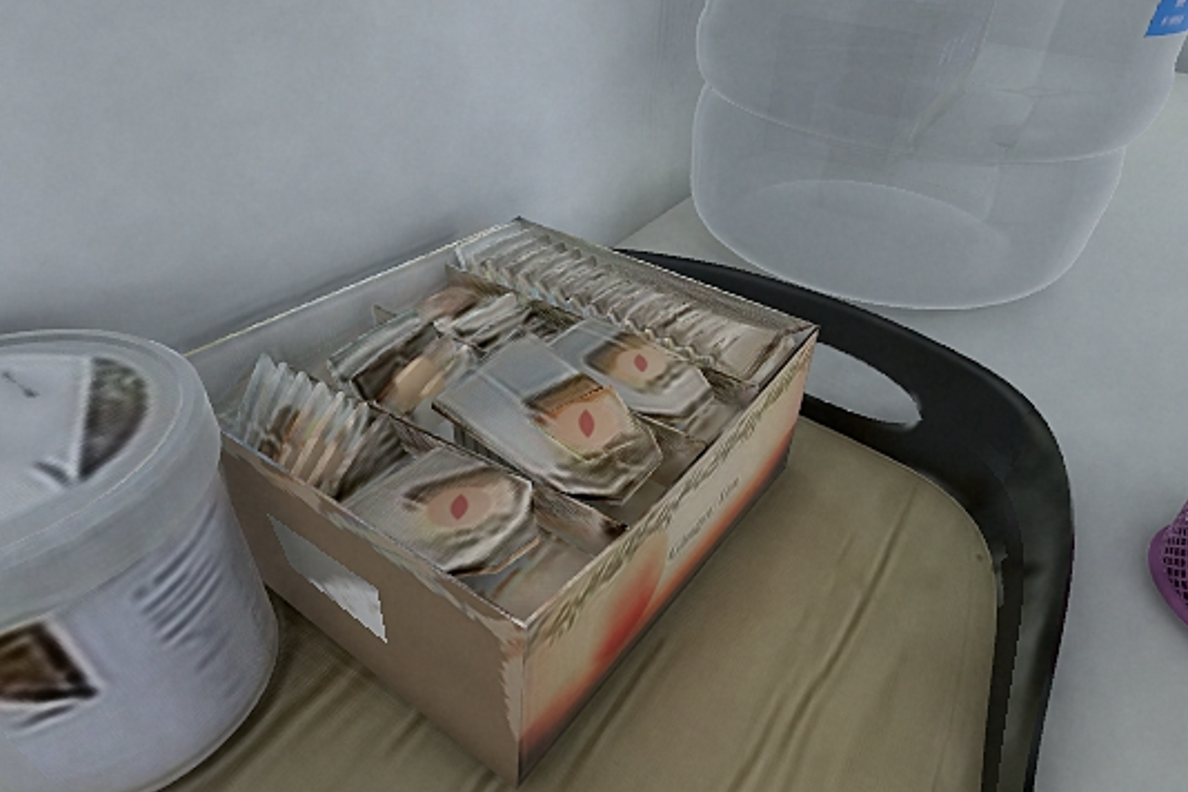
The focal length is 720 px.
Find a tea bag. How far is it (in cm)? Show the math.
Pixel: (555, 434)
Edges: (475, 365), (642, 482)
Apparent size = √((642 - 475)² + (482 - 365)²) = 204 px
Actual size ≈ 6.3 cm
Distance from the camera = focal length × actual size / apparent size = 720 × 6.3 / 204 = 22.2 cm
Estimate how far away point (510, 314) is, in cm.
27.4
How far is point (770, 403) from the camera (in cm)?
25.0
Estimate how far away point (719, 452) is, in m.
0.222
